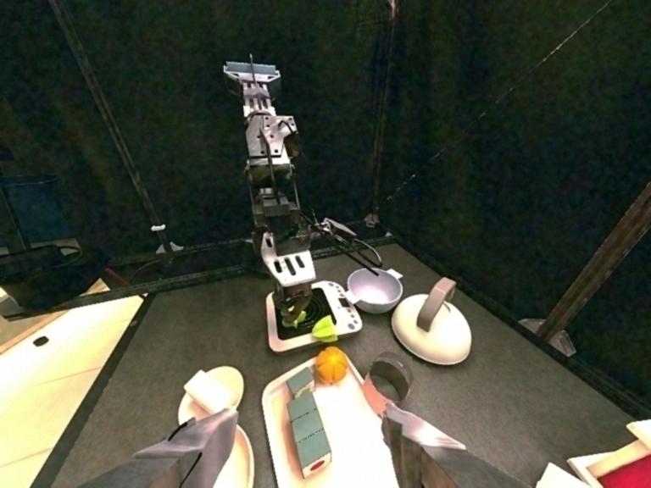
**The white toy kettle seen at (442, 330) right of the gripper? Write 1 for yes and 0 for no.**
1

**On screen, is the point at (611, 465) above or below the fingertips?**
below

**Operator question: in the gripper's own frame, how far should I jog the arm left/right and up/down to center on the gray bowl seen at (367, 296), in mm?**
right 107 millimeters, down 69 millimeters

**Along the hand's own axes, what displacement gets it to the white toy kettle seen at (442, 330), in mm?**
right 200 millimeters, down 82 millimeters, forward 250 millimeters

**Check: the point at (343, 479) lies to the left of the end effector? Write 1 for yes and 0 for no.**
0

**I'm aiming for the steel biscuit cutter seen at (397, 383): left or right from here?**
right

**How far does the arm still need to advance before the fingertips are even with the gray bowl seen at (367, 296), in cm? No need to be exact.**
approx. 40 centimeters

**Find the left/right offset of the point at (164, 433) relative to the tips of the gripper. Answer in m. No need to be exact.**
left 0.21 meters

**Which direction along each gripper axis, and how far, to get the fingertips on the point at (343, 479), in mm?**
right 27 millimeters, down 207 millimeters, forward 145 millimeters

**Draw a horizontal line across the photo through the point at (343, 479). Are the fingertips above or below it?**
above

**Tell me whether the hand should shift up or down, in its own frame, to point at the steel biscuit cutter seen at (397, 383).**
down

